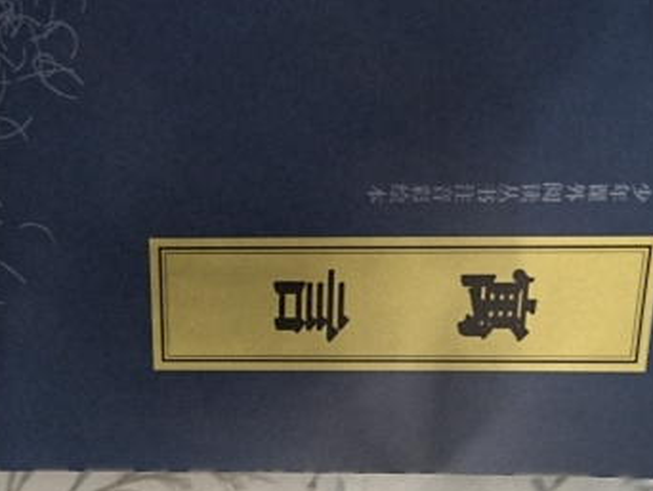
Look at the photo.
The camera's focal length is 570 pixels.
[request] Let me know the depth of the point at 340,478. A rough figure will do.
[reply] Approx. 13 centimeters.
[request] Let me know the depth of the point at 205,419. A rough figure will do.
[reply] Approx. 11 centimeters.
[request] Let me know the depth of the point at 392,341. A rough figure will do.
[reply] Approx. 11 centimeters.
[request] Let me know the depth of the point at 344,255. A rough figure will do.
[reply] Approx. 11 centimeters.
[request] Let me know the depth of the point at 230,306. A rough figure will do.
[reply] Approx. 10 centimeters.
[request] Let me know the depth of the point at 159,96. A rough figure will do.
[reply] Approx. 9 centimeters.
